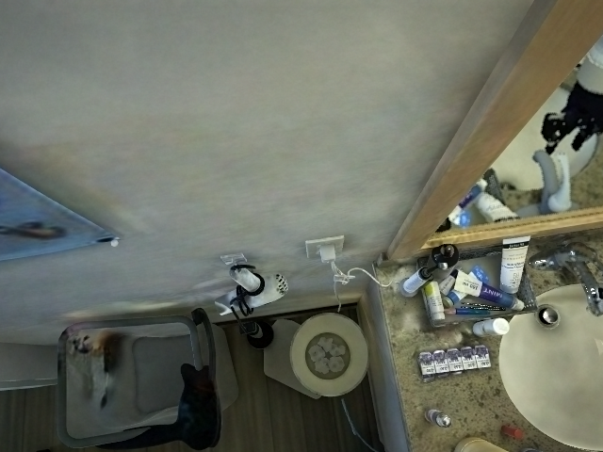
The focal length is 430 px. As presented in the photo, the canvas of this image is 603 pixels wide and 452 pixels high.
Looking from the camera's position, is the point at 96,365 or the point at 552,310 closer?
the point at 552,310

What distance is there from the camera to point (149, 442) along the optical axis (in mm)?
1095

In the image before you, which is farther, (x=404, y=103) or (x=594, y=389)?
(x=594, y=389)

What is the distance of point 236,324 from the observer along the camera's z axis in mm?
1767

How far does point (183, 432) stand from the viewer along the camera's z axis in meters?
1.105

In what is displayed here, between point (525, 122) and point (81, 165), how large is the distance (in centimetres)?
43.5

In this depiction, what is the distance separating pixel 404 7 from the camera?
0.927 ft

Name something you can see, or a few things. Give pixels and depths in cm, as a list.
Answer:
- white tube (513,263): 92.5 cm
- faucet (591,291): 90.3 cm
- laundry hamper (171,376): 149.1 cm
- hair dryer (245,296): 97.5 cm
- tray (470,299): 97.8 cm
- white waste bin (318,360): 170.3 cm

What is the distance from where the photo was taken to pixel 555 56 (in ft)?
1.072

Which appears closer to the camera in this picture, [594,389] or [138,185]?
[138,185]

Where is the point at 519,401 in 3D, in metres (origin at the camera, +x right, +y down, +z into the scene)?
(0.509, 0.411, 1.008)

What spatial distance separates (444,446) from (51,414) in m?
1.591

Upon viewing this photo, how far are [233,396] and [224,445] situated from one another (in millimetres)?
270

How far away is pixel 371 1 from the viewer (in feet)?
0.899

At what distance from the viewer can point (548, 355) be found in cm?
108.0

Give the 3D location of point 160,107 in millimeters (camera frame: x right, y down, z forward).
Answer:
(-114, -96, 347)

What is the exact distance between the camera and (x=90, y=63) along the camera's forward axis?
290mm

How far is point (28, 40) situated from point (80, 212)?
29.0 centimetres
